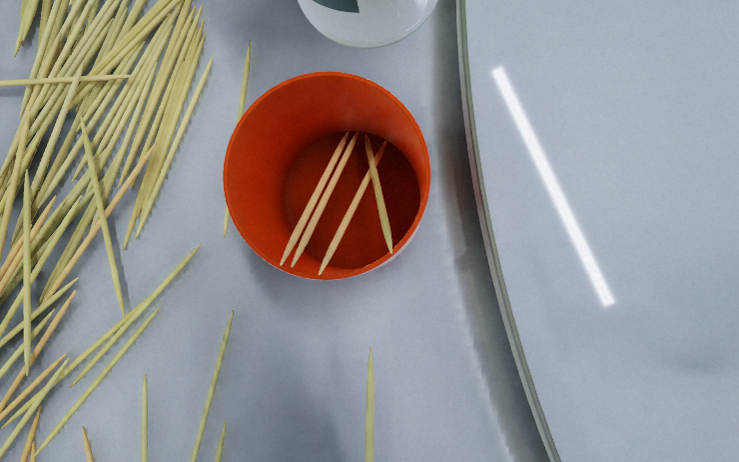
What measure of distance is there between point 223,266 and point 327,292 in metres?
0.03

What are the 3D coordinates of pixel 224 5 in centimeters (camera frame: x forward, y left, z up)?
(16.2, 4.5, 7.1)

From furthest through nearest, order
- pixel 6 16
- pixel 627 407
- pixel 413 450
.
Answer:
pixel 6 16, pixel 413 450, pixel 627 407

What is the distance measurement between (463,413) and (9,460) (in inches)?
5.58

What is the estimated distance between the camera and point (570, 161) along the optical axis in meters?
0.12

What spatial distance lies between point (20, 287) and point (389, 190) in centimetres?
12.0

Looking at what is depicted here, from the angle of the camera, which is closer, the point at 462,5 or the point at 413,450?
the point at 462,5

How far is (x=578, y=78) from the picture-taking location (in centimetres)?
12.2

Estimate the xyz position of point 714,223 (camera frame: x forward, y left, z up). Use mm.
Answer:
(117, -83, 2)

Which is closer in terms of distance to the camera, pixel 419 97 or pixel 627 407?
pixel 627 407

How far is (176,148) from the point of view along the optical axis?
158mm

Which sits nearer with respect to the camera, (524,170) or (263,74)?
(524,170)

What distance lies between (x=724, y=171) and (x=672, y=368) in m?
0.05

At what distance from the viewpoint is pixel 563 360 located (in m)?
0.12

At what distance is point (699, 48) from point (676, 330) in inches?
2.70

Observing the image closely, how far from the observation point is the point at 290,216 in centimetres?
15.3

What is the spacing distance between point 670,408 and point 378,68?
122 millimetres

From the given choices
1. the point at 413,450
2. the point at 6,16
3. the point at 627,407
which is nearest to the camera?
the point at 627,407

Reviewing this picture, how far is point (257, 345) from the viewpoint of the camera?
0.506ft

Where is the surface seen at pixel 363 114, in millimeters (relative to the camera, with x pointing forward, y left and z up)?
(134, 1, 31)

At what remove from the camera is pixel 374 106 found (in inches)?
4.81

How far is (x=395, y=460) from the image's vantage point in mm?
148

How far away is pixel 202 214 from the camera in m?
0.16
